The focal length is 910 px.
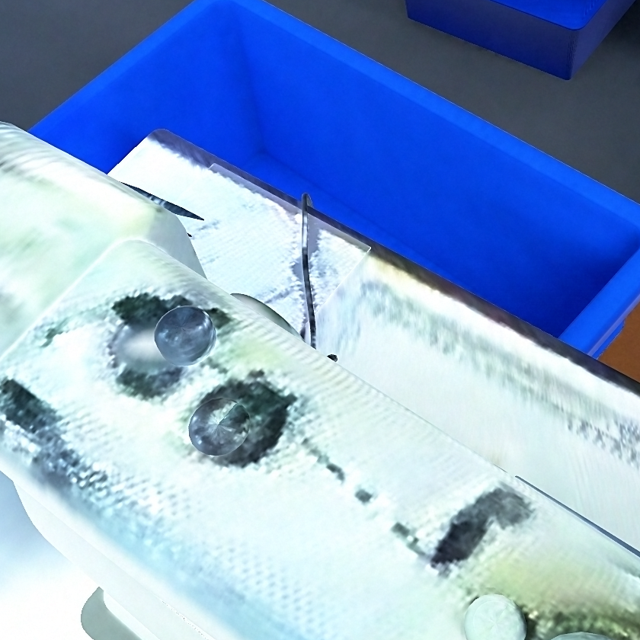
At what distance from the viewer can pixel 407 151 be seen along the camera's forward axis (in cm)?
84.9

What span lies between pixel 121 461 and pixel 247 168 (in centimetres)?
79.8

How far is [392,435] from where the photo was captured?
28.3cm

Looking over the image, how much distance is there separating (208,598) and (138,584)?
76 mm

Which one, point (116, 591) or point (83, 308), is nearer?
point (83, 308)

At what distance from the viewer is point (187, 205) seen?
2.084 ft

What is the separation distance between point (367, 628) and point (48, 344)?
5.80 inches

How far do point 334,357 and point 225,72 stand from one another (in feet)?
2.00

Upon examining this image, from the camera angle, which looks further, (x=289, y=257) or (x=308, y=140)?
(x=308, y=140)

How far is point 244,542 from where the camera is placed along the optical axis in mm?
272

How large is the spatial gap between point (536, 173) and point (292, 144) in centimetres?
34.1

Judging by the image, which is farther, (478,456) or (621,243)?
(621,243)

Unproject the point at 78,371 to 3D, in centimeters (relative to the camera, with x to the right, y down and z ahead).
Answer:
(-8.2, 1.8, 31.1)

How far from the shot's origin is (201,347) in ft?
0.99

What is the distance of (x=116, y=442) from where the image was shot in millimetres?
295

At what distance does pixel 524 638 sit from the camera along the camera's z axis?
244 mm

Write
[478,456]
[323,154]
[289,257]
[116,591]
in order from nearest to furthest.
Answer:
[478,456] < [116,591] < [289,257] < [323,154]

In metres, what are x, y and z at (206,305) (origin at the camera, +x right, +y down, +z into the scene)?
(-0.040, -0.005, 0.318)

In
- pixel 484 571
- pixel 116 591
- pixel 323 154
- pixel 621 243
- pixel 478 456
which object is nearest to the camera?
pixel 484 571

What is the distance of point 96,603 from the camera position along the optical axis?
499 mm

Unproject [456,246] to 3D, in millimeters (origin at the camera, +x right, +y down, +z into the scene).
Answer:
(134, -72, 896)

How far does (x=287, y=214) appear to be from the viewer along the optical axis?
61.8 cm

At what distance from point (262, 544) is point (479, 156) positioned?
56.6 cm
